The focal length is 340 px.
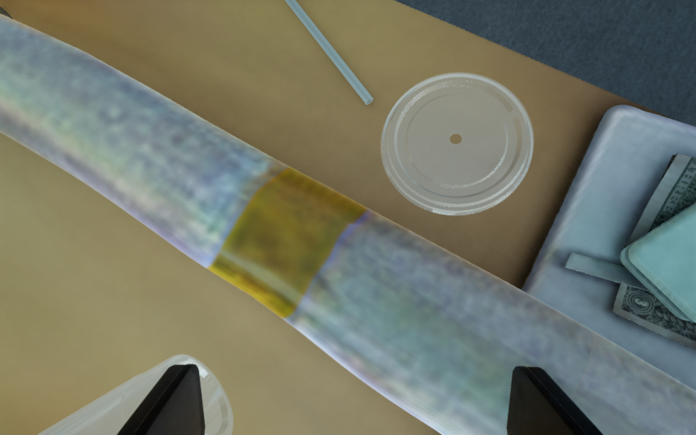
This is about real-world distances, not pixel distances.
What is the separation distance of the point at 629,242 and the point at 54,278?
37.5cm

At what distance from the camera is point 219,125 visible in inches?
10.00

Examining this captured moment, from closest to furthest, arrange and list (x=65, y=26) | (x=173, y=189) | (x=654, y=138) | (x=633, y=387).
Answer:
1. (x=633, y=387)
2. (x=173, y=189)
3. (x=654, y=138)
4. (x=65, y=26)

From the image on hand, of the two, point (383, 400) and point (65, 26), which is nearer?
point (383, 400)

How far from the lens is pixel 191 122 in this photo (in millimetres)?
178

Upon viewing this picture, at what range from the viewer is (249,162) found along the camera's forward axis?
6.51 inches

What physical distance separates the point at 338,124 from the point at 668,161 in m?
0.191

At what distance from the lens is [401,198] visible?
0.224 meters

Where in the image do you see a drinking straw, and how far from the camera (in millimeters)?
(293, 5), 252 millimeters

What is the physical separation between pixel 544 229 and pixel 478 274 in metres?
0.092

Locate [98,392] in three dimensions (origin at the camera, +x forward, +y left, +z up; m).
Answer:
(0.236, 0.171, -0.120)

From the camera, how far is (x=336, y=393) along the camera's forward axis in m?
0.211

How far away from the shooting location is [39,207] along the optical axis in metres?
0.268

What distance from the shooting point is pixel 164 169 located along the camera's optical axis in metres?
0.170

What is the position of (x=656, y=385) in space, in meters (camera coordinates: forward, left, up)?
(0.123, -0.110, -0.060)

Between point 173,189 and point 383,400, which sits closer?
point 173,189

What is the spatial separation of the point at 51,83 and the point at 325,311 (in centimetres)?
20.2

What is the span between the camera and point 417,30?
0.240m
